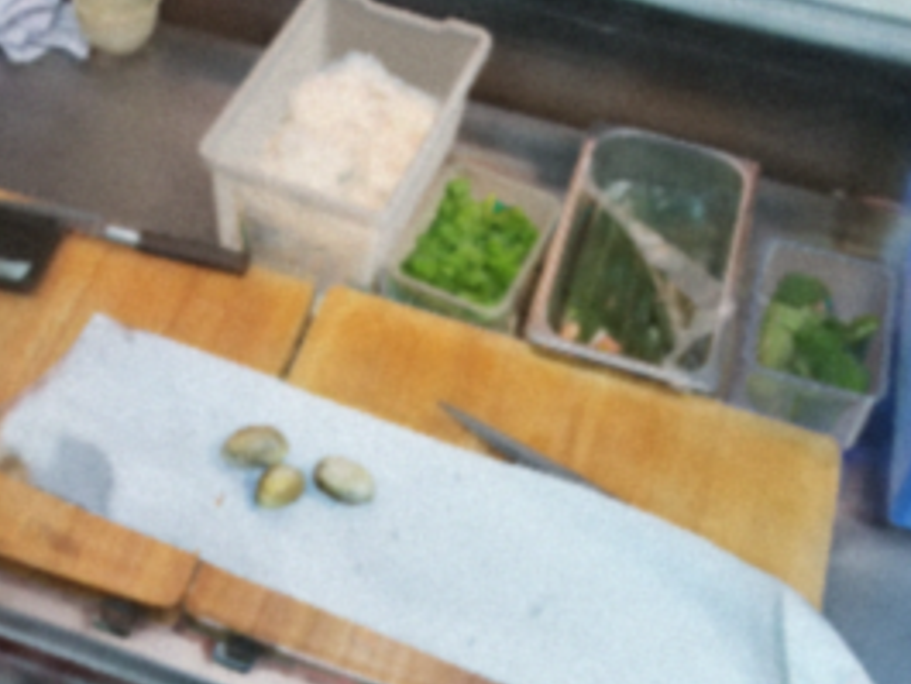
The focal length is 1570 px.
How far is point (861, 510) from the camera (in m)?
1.412
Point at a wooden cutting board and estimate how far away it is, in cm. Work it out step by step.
Pixel: (720, 465)
Opposite edges: (319, 306), (831, 527)
Size in pixels = √((831 − 319)² + (527 − 306)²) = 558 px
Real size ≈ 49.3 cm
Distance from the camera = focal length × real size ÷ size in pixels = 1570 × 49.3 ÷ 558 = 138.7 cm
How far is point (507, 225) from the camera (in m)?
1.588
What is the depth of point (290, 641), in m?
1.266
